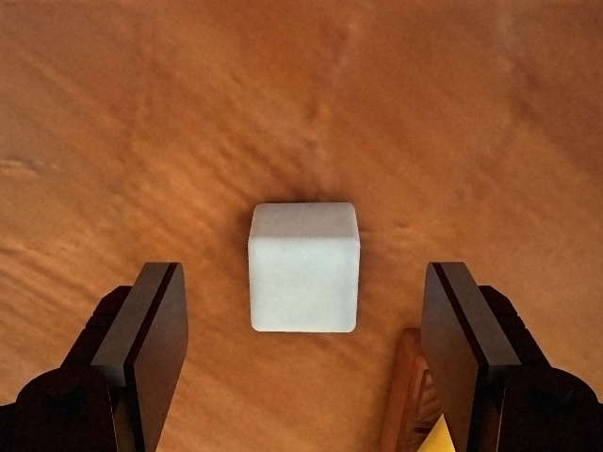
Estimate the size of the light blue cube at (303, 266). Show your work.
Actual size ≈ 3.0 cm
Edge pixels: (303, 203), (303, 331)
Apparent size = 331 - 203 = 128 px
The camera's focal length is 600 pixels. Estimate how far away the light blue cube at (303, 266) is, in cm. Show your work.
Depth = focal length × actual size / apparent size = 600 × 3.0 / 128 = 14.1 cm
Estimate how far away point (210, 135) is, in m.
0.143
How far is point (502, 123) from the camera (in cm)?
14.1
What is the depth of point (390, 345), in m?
0.168
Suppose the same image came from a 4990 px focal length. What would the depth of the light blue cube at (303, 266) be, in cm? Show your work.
Depth = focal length × actual size / apparent size = 4990 × 3.0 / 128 = 117.0 cm
